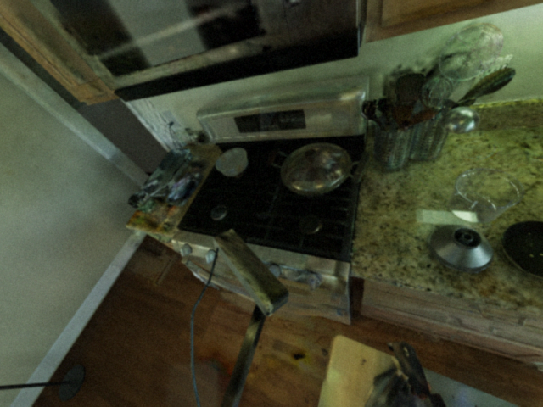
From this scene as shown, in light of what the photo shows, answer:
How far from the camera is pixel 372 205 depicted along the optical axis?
29.65 inches

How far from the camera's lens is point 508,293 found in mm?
510

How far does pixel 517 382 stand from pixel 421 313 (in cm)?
70.5

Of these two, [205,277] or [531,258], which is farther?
[205,277]

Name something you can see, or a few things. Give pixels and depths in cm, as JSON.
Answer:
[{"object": "large pan", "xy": [362, 167], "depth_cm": 69.7}, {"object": "whisk", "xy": [436, 77], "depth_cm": 60.5}, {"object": "clear container", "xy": [490, 195], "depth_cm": 63.4}, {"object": "stove grate", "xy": [209, 177], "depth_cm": 111.2}]

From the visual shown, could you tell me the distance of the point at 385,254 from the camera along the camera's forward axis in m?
0.65

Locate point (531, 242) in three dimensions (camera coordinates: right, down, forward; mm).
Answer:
(676, 103, 550)

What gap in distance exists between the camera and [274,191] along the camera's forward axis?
936mm

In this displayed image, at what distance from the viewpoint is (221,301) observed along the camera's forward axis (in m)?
1.67

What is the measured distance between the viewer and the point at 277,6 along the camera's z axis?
1.239ft

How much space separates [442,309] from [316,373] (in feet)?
2.94

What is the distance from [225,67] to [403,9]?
37.5cm

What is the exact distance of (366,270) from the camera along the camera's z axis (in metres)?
0.64

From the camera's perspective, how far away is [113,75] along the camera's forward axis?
0.63m

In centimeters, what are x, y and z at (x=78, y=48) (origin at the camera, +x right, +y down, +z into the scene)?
(-54.5, -43.7, 58.3)

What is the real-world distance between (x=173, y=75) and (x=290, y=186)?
49.8 centimetres

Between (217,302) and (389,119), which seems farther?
(217,302)

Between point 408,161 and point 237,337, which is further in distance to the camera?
point 237,337
